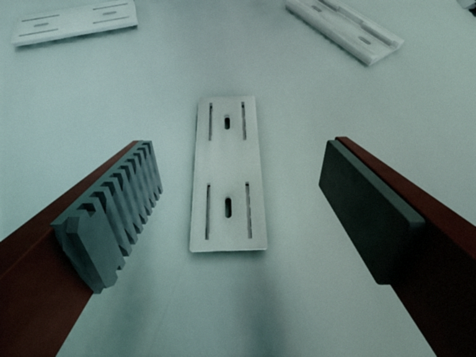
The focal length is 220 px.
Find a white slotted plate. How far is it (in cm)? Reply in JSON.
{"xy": [237, 160], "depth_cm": 13.6}
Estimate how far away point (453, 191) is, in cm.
13.5
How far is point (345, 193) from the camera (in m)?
0.061
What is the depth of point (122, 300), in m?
0.111
